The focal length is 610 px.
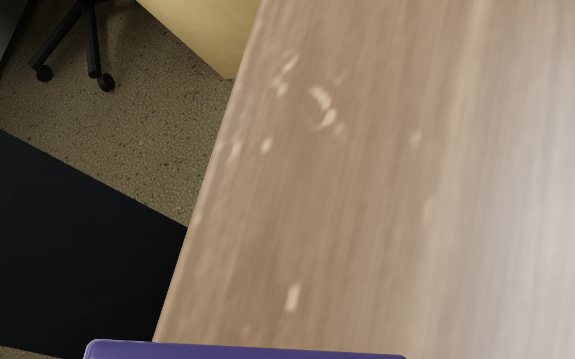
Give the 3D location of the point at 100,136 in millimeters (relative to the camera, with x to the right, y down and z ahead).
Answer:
(-578, -133, 1895)

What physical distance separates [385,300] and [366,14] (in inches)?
5.00

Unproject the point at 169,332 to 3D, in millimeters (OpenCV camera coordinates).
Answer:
(-49, 63, 253)

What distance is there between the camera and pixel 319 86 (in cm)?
26.5

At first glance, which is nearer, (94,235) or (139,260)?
(94,235)

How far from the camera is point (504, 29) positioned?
0.229 metres

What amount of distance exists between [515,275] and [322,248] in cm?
7.0

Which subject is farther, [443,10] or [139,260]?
[139,260]

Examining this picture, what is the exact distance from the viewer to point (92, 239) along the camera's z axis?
49.8 cm

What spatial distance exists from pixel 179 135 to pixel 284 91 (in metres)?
1.467

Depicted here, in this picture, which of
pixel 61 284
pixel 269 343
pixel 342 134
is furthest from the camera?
pixel 61 284

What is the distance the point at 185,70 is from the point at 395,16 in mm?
1609

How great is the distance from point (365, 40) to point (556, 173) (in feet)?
0.331

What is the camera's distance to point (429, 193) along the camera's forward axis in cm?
21.8

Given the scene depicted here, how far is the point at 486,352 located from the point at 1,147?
366 millimetres

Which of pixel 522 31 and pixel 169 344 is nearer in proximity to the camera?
pixel 169 344

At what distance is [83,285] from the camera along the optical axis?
1.615ft

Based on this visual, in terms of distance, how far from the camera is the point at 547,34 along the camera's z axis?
219 millimetres

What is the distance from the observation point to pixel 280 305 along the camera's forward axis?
231 millimetres

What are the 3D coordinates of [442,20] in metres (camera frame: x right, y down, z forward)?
(0.062, -0.063, 0.245)

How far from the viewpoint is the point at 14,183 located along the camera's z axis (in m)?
0.440

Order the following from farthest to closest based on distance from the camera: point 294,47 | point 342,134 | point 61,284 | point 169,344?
point 61,284 → point 294,47 → point 342,134 → point 169,344

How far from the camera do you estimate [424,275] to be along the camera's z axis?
0.207m
